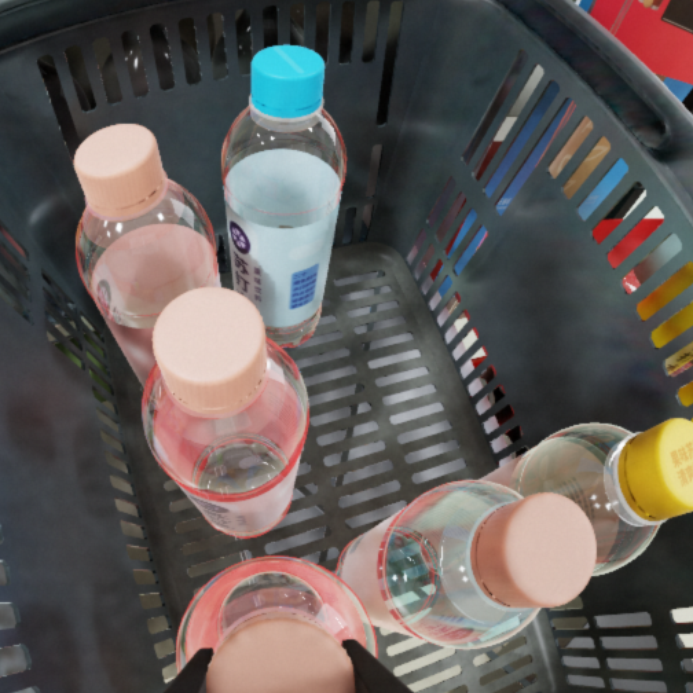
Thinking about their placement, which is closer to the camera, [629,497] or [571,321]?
[629,497]

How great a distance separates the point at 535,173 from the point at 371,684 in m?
0.255

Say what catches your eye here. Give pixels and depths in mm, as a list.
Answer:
- blue capped bottle [286, 252]: 257 mm
- pink capped bottle [393, 567]: 153 mm

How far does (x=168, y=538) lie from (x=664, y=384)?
0.291 meters

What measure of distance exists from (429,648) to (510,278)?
0.233 meters

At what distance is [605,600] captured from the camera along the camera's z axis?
9.45 inches

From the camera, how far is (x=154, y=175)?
0.529ft

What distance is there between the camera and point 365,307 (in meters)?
0.390

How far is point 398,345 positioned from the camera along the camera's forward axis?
1.234 feet

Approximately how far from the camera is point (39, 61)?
0.850ft

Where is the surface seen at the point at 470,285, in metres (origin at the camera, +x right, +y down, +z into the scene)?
(0.081, -0.041, 0.328)

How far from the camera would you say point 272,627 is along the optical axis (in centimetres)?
8.1

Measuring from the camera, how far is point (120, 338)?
223mm

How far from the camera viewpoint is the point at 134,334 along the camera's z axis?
0.694 feet

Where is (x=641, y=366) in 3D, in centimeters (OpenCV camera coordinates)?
(13.8, 0.3, 21.3)

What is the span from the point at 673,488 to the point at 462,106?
0.827ft

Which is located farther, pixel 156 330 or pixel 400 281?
pixel 400 281
